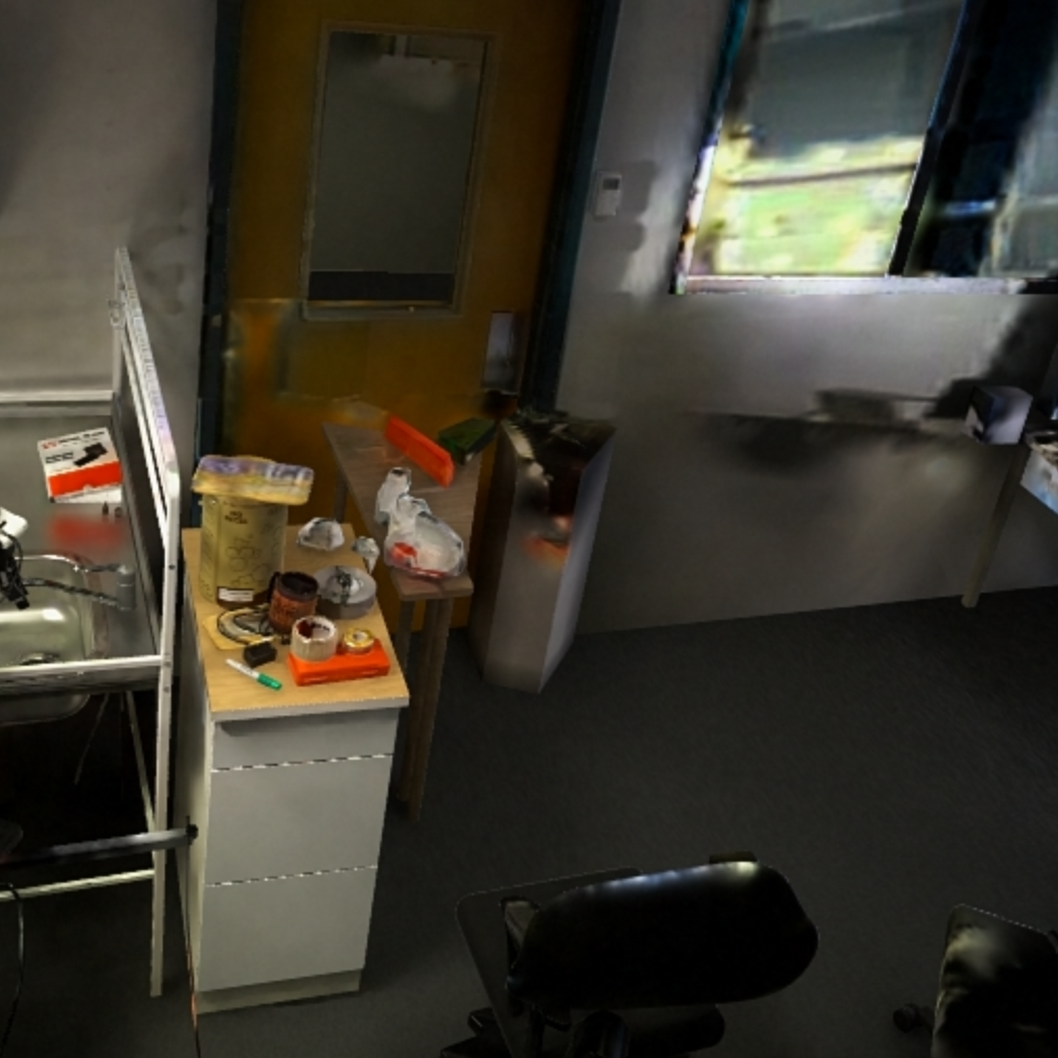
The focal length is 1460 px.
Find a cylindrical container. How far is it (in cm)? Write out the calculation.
Position in the image: (226, 579)
Edge pixels: (200, 551), (283, 551)
Span in the image = 283 - 200 = 83 px
Physical span ≈ 17.3 cm
Distance = focal length · physical span / span in the image = 1460 · 17.3 / 83 = 304.3 cm
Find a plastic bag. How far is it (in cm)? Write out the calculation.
Position in the image: (412, 543)
Edge pixels: (384, 552), (433, 515)
Span in the image = √((433 - 384)² + (552 - 515)²) = 61 px
Physical span ≈ 14.6 cm
Distance = focal length · physical span / span in the image = 1460 · 14.6 / 61 = 349.4 cm
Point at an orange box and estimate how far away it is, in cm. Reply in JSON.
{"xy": [443, 464], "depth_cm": 384.9}
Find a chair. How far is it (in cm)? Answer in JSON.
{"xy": [606, 944], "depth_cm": 261.1}
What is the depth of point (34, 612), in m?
3.25
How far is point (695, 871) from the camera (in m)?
2.61
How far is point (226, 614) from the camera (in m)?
3.11
